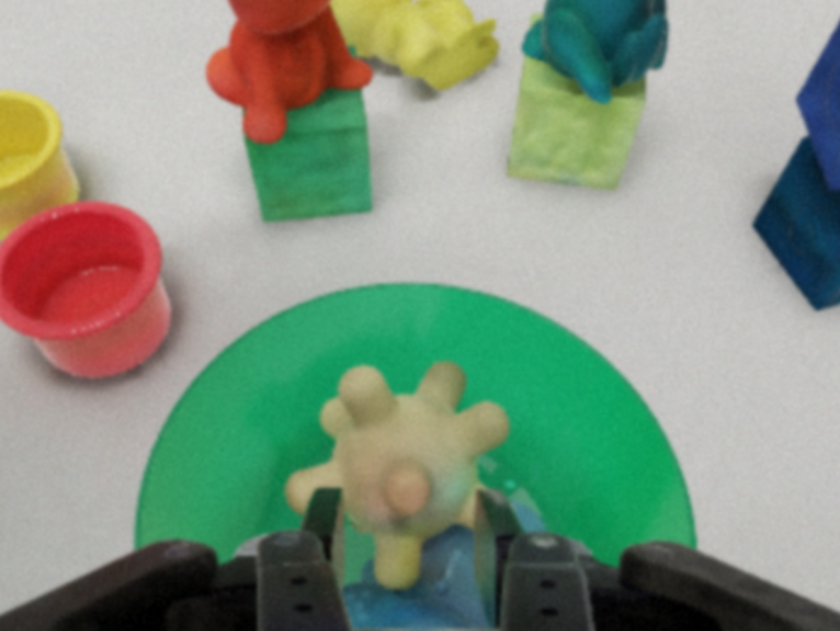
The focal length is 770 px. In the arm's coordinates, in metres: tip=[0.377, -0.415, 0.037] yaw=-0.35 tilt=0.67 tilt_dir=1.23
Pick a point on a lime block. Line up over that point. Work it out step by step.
Lime block: at (557, 134)
Going straight down, the gripper lands at: (404, 600)
Error right in the image ~ 0.073 m
Error up in the image ~ 0.213 m
Image right, in the arm's axes = (cos(yaw), sin(yaw)) = (cos(-0.35), sin(-0.35)) = (0.939, -0.343)
Image up, in the arm's axes = (-sin(yaw), cos(yaw)) = (0.343, 0.939)
Move = error right * image right + error up * image up = 0.073 * (0.939, -0.343) + 0.213 * (0.343, 0.939) = (0.142, 0.175) m
Target = tip + move = (0.377, -0.415) + (0.142, 0.175) = (0.519, -0.240) m
Distance to move = sqrt(0.142**2 + 0.175**2) = 0.225 m
Lined up before the move (within 0.02 m)? 0.225 >= 0.02, so no
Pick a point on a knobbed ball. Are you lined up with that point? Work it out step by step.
Knobbed ball: at (423, 484)
Going straight down, the gripper lands at: (404, 600)
Error right in the image ~ 0.005 m
Error up in the image ~ 0.021 m
Image right, in the arm's axes = (cos(yaw), sin(yaw)) = (cos(-0.35), sin(-0.35)) = (0.939, -0.343)
Image up, in the arm's axes = (-sin(yaw), cos(yaw)) = (0.343, 0.939)
Move = error right * image right + error up * image up = 0.005 * (0.939, -0.343) + 0.021 * (0.343, 0.939) = (0.012, 0.018) m
Target = tip + move = (0.377, -0.415) + (0.012, 0.018) = (0.389, -0.397) m
Distance to move = sqrt(0.012**2 + 0.018**2) = 0.022 m
Lined up (within 0.02 m)? 0.022 >= 0.02, so no
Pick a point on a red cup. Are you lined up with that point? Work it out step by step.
Red cup: at (105, 326)
Going straight down, the gripper lands at: (404, 600)
Error right in the image ~ -0.112 m
Error up in the image ~ 0.102 m
Image right, in the arm's axes = (cos(yaw), sin(yaw)) = (cos(-0.35), sin(-0.35)) = (0.939, -0.343)
Image up, in the arm's axes = (-sin(yaw), cos(yaw)) = (0.343, 0.939)
Move = error right * image right + error up * image up = -0.112 * (0.939, -0.343) + 0.102 * (0.343, 0.939) = (-0.070, 0.134) m
Target = tip + move = (0.377, -0.415) + (-0.070, 0.134) = (0.307, -0.281) m
Distance to move = sqrt((-0.070)**2 + 0.134**2) = 0.151 m
Lined up (within 0.02 m)? 0.151 >= 0.02, so no
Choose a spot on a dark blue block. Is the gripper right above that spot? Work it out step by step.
Dark blue block: at (838, 265)
Going straight down, the gripper lands at: (404, 600)
Error right in the image ~ 0.182 m
Error up in the image ~ 0.139 m
Image right, in the arm's axes = (cos(yaw), sin(yaw)) = (cos(-0.35), sin(-0.35)) = (0.939, -0.343)
Image up, in the arm's axes = (-sin(yaw), cos(yaw)) = (0.343, 0.939)
Move = error right * image right + error up * image up = 0.182 * (0.939, -0.343) + 0.139 * (0.343, 0.939) = (0.219, 0.068) m
Target = tip + move = (0.377, -0.415) + (0.219, 0.068) = (0.596, -0.347) m
Distance to move = sqrt(0.219**2 + 0.068**2) = 0.229 m
Lined up (within 0.02 m)? 0.229 >= 0.02, so no
